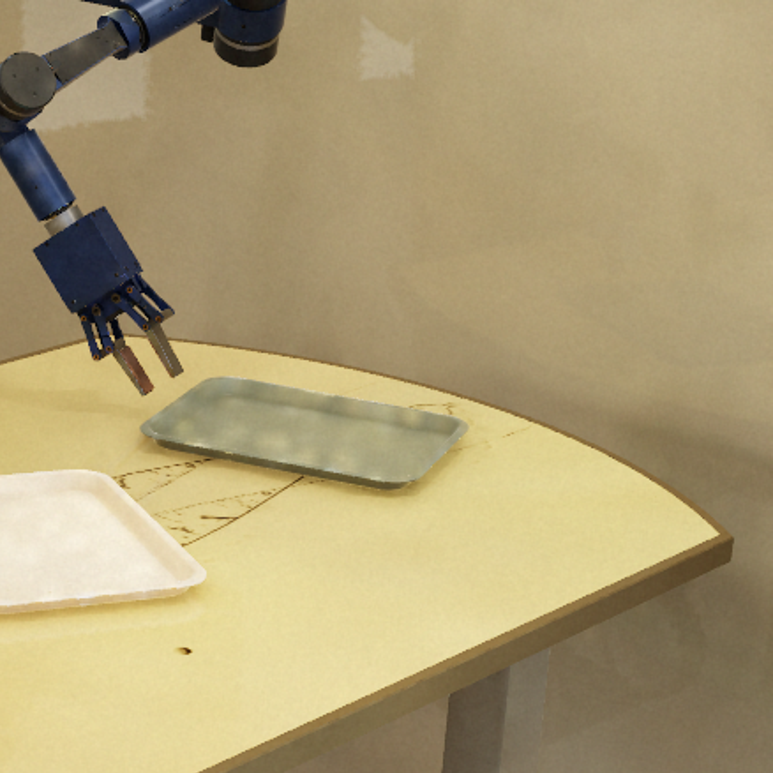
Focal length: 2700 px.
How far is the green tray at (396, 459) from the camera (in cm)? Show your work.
Real size ≈ 30.4 cm
Edge pixels: (164, 407), (440, 457)
Size in the image = √((440 - 164)² + (457 - 407)²) = 280 px
Depth = focal length × real size / size in the image = 2700 × 30.4 / 280 = 293.1 cm
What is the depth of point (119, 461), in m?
2.736
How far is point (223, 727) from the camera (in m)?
2.160
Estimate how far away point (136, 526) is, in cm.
254.3
